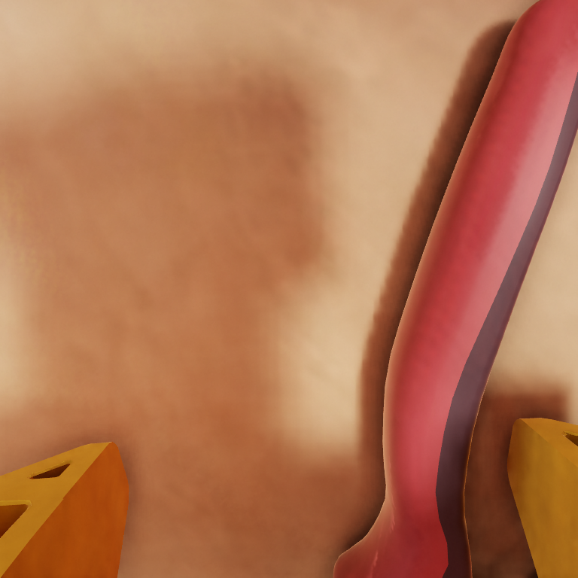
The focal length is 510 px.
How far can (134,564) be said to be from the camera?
11.5 centimetres

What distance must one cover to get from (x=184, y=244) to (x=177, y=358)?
0.023m

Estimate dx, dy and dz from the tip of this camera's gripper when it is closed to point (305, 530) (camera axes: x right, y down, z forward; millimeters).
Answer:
(-1, 23, 16)

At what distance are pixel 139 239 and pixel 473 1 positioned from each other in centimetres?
7.2

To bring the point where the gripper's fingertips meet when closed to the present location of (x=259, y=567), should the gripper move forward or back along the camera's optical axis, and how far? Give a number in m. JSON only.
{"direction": "forward", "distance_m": 0.019}

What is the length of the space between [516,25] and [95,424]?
4.15 inches

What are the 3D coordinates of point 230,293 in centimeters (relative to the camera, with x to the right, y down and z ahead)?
(-1.1, 0.1, 10.0)

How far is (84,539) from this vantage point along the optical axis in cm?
7.7

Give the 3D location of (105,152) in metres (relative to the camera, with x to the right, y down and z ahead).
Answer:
(-0.034, -0.025, 0.095)

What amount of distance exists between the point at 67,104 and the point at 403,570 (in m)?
0.102

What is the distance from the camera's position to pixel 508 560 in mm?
111

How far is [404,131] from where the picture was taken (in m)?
0.092

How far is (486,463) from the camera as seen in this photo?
10.6 cm

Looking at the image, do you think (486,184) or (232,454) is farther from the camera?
(232,454)

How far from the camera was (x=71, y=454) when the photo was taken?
0.086 m

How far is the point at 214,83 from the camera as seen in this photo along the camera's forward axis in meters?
0.092

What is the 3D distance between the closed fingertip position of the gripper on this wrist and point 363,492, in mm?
23

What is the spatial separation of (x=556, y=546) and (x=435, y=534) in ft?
0.060

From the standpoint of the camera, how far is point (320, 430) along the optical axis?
10.6 centimetres

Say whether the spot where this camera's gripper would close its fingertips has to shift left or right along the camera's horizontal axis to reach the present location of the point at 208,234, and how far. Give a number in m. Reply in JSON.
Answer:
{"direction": "left", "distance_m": 0.020}

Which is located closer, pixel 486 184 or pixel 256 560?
pixel 486 184

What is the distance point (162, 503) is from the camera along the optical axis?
11.1 centimetres

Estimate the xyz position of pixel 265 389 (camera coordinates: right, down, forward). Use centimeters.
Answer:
(-0.5, 2.0, 10.4)
